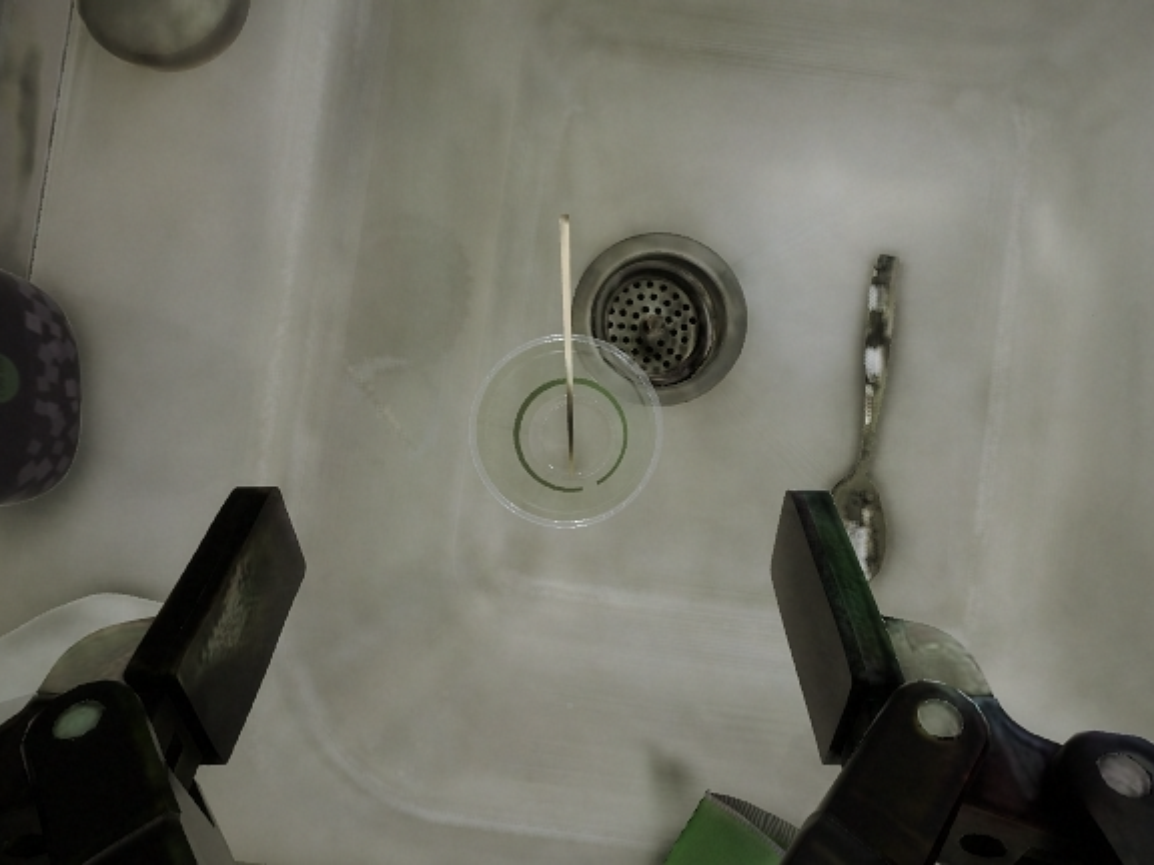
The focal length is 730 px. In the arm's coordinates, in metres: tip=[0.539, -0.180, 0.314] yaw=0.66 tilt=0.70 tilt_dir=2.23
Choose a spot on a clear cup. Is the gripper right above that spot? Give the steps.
Clear cup: pixel (600, 487)
Going straight down, the gripper lands at: (579, 463)
Error right in the image ≈ 0.012 m
Error up in the image ≈ -0.013 m
Image right, in the arm's axes = (cos(yaw), sin(yaw)) = (cos(0.66), sin(0.66)) = (0.790, 0.613)
Image up, in the arm's axes = (-sin(yaw), cos(yaw)) = (-0.613, 0.790)
Move = error right × image right + error up × image up = 0.012 × (0.790, 0.613) + (-0.013) × (-0.613, 0.790) = (0.017, -0.003) m
Target = tip + move = (0.539, -0.180) + (0.017, -0.003) = (0.556, -0.183) m
Length of the move = √(0.017² + (-0.003)²) = 0.017 m
Lined up (within 0.02 m)? 0.017 < 0.02, so yes
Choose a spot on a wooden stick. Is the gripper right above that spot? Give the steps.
Wooden stick: pixel (565, 307)
Going straight down, the gripper lands at: (579, 463)
Error right in the image ≈ -0.004 m
Error up in the image ≈ 0.071 m
Image right, in the arm's axes = (cos(yaw), sin(yaw)) = (cos(0.66), sin(0.66)) = (0.790, 0.613)
Image up, in the arm's axes = (-sin(yaw), cos(yaw)) = (-0.613, 0.790)
Move = error right × image right + error up × image up = -0.004 × (0.790, 0.613) + 0.071 × (-0.613, 0.790) = (-0.047, 0.054) m
Target = tip + move = (0.539, -0.180) + (-0.047, 0.054) = (0.492, -0.126) m
Length of the move = √((-0.047)² + 0.054²) = 0.072 m
Lined up (within 0.02 m)? 0.072 ≥ 0.02, so no
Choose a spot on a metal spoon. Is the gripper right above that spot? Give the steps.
Metal spoon: pixel (870, 523)
Going straight down, the gripper lands at: (579, 463)
Error right in the image ≈ 0.182 m
Error up in the image ≈ -0.038 m
Image right, in the arm's axes = (cos(yaw), sin(yaw)) = (cos(0.66), sin(0.66)) = (0.790, 0.613)
Image up, in the arm's axes = (-sin(yaw), cos(yaw)) = (-0.613, 0.790)
Move = error right × image right + error up × image up = 0.182 × (0.790, 0.613) + (-0.038) × (-0.613, 0.790) = (0.167, 0.082) m
Target = tip + move = (0.539, -0.180) + (0.167, 0.082) = (0.706, -0.098) m
Length of the move = √(0.167² + 0.082²) = 0.186 m
Lined up (within 0.02 m)? 0.186 ≥ 0.02, so no
